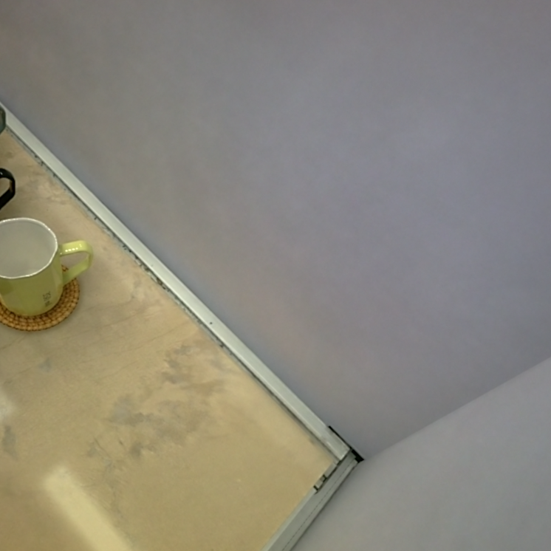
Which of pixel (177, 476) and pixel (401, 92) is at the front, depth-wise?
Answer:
pixel (401, 92)
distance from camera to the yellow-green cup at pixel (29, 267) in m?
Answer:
0.654
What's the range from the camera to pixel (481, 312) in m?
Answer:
0.397
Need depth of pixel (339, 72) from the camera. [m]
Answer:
0.364
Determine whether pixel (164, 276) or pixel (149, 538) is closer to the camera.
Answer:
pixel (149, 538)
